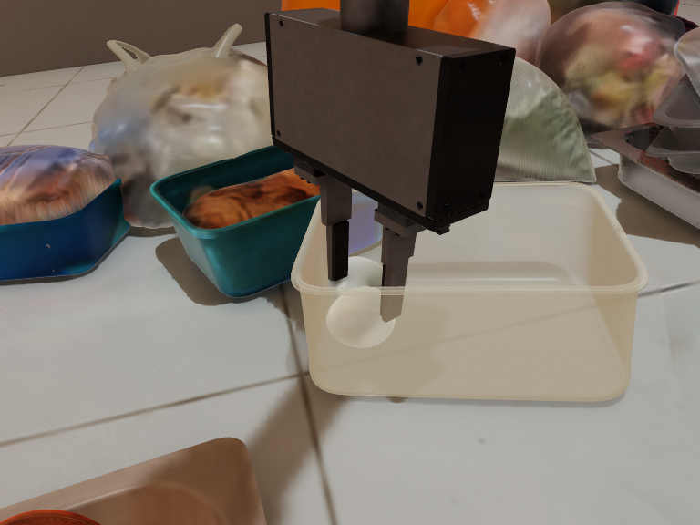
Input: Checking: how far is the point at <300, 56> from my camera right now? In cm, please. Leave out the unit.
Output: 31.8
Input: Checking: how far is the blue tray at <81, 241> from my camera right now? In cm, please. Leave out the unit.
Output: 51.3
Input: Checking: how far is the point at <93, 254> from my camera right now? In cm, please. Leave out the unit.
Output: 53.4
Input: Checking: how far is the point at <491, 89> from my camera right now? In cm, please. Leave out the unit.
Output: 25.7
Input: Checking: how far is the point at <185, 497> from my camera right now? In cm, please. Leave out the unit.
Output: 25.6
